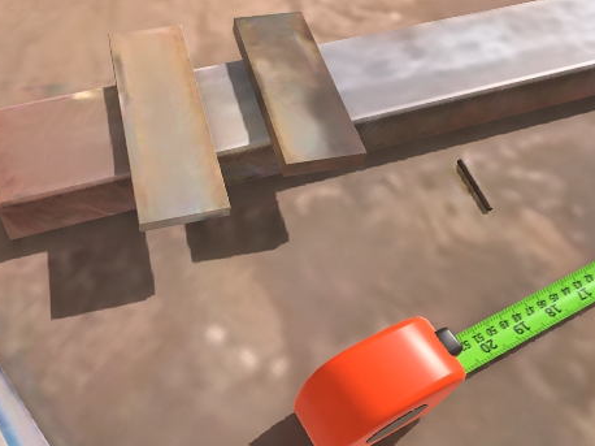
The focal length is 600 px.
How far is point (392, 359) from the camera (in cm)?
26.2
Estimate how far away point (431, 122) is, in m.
0.42
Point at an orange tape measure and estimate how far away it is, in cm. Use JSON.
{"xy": [373, 393], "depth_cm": 25.4}
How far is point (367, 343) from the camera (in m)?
0.27
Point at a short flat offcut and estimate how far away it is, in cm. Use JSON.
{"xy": [187, 170], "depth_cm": 34.3}
